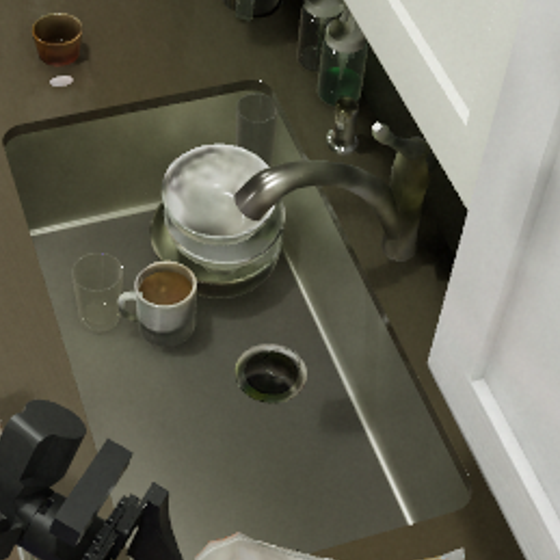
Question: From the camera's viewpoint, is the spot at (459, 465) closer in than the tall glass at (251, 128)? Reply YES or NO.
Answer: YES

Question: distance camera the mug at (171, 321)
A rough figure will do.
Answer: The depth is 1.8 m.

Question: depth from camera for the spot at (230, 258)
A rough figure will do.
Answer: Somewhere near 1.9 m.

